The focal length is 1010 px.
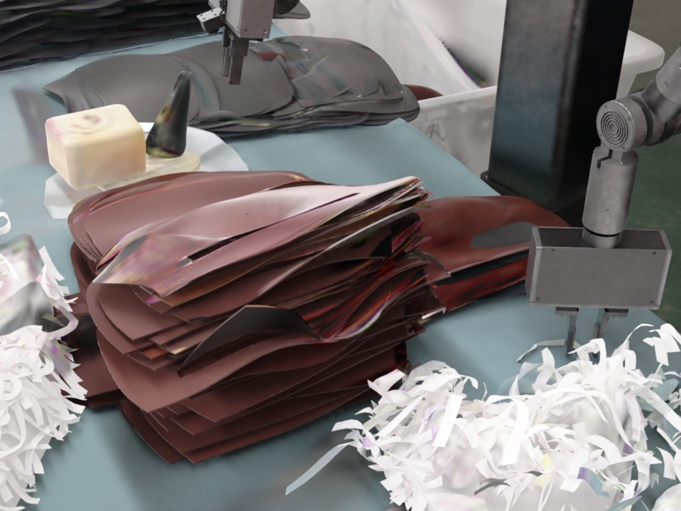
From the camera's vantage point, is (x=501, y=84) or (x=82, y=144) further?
(x=501, y=84)

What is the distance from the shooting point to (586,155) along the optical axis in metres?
1.601

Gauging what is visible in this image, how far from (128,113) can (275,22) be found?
3.330 ft

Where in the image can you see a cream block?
[94, 162]

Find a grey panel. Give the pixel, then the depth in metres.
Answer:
(321, 87), 1.803 metres

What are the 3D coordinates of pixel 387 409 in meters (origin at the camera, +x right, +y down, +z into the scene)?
(0.049, 0.158, 1.041)

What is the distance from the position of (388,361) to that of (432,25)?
1.721m

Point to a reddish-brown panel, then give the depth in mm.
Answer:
(157,270), 992 mm

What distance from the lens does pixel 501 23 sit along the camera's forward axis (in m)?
2.640

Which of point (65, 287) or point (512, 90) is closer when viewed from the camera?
point (65, 287)

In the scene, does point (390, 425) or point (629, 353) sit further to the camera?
point (629, 353)

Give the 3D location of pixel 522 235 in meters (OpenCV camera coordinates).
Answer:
(0.260, -0.029, 1.440)

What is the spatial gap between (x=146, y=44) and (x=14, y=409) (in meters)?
1.152

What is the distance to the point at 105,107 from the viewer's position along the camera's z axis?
1557 mm

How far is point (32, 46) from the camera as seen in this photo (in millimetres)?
1943

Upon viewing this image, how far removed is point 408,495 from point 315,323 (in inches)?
7.85

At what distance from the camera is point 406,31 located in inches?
104.87

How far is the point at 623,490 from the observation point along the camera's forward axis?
103.4 cm

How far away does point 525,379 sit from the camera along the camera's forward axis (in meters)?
1.200

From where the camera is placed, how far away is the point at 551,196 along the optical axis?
1595mm
